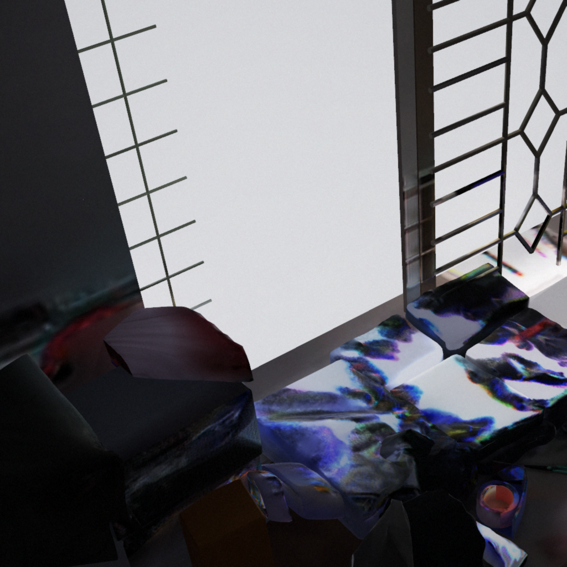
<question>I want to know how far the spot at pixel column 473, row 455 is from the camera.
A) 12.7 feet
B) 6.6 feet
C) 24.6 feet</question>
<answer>B</answer>
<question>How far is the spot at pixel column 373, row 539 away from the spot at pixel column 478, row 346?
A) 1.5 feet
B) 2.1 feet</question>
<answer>B</answer>
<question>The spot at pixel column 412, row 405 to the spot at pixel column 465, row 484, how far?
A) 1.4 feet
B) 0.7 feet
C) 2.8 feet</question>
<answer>B</answer>
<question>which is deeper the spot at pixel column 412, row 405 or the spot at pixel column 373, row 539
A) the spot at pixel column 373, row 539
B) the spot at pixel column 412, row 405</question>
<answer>B</answer>
